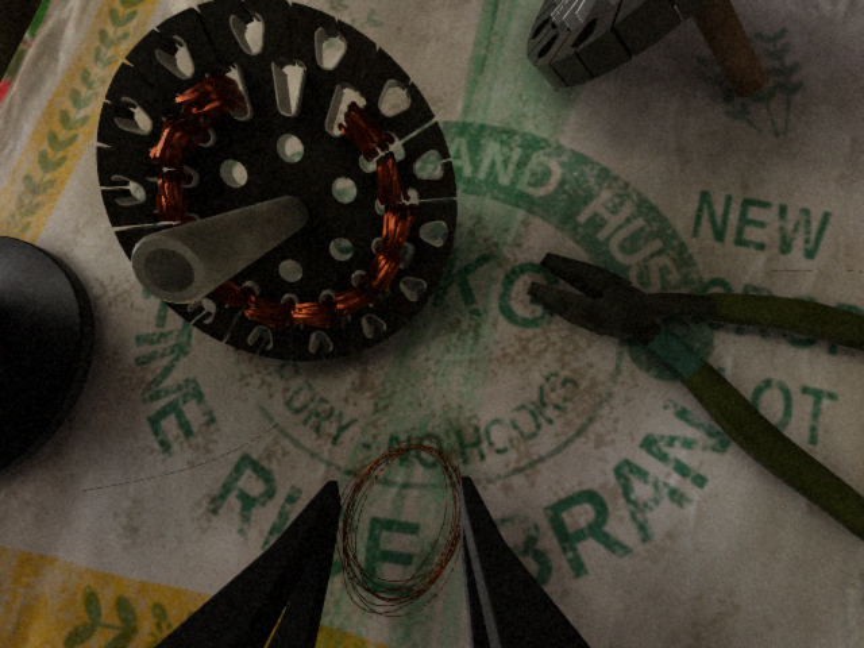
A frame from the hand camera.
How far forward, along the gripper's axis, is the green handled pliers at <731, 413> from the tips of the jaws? That'd be 0.026 meters.
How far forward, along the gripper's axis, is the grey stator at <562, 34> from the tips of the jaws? That'd be 0.107 meters.
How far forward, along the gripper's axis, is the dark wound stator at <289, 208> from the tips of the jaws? That'd be 0.031 meters.
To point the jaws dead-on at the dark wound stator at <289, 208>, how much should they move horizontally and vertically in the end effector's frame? To line the gripper up with the dark wound stator at <289, 208> in its own frame, it should move 0.034 meters to the left and 0.091 meters up.
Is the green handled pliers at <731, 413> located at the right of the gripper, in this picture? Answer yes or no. yes
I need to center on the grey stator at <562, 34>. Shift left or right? Right, that's it.
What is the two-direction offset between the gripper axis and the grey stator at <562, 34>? Aligning the claw with the grey stator at <562, 34> in gripper coordinates takes 0.068 meters to the right and 0.153 meters up.
